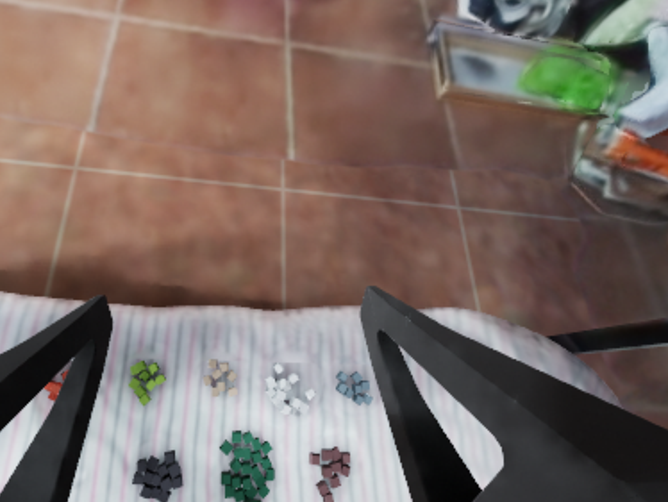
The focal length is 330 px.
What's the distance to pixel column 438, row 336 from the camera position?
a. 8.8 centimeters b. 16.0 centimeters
a
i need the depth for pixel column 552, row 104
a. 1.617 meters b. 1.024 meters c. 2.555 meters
a
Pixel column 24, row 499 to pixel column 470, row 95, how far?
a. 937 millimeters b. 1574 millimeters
b
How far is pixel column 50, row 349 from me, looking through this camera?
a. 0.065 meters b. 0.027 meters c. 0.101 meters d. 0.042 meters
a
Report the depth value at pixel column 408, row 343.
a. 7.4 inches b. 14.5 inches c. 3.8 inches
c
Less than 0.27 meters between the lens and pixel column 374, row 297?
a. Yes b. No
a
